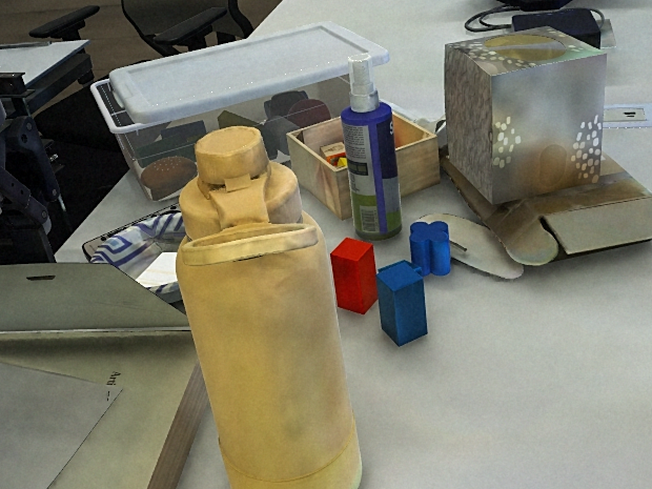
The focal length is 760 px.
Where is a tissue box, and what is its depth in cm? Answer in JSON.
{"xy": [497, 92], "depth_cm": 66.5}
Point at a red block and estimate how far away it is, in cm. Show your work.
Location: (357, 298)
Opposite edges: (350, 237), (359, 313)
Apparent size = sqrt((359 - 350)**2 + (313 - 237)**2) = 77 px
Real size ~ 6.9 cm
Distance = focal length * real size / apparent size = 760 * 6.9 / 77 = 68.1 cm
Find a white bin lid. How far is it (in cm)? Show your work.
Location: (221, 73)
Opposite edges: (115, 100), (371, 41)
Apparent size = sqrt((371 - 115)**2 + (100 - 41)**2) = 263 px
Real size ~ 33.9 cm
Distance = focal length * real size / apparent size = 760 * 33.9 / 263 = 98.0 cm
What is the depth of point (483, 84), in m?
0.68
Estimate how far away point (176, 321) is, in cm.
59.8
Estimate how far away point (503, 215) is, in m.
0.72
